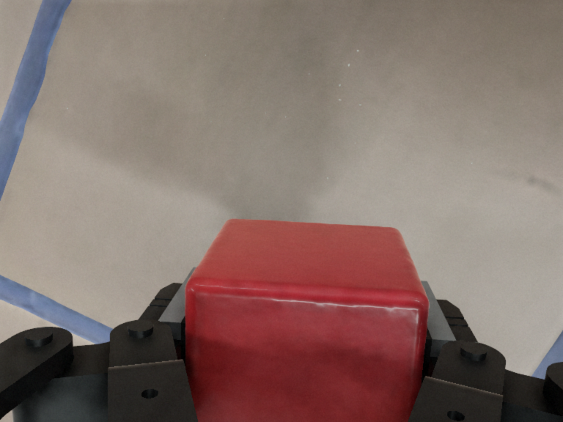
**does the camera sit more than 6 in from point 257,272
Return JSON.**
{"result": false}

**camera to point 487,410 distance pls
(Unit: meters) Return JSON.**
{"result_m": 0.084}

